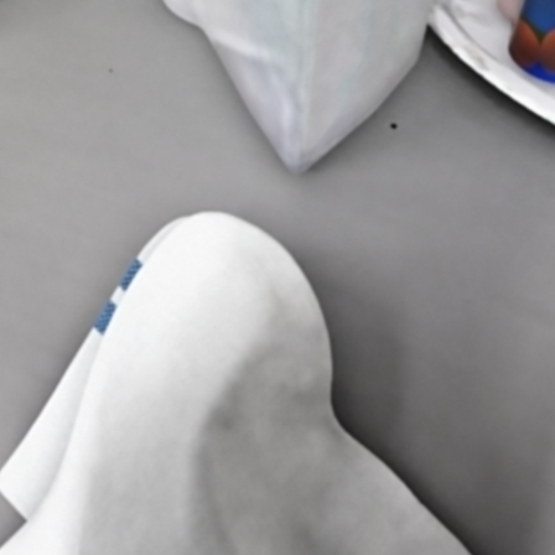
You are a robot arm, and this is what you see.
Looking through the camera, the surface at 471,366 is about 20.4cm away.
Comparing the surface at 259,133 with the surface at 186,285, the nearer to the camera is the surface at 186,285.
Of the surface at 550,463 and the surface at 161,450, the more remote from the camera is the surface at 550,463.
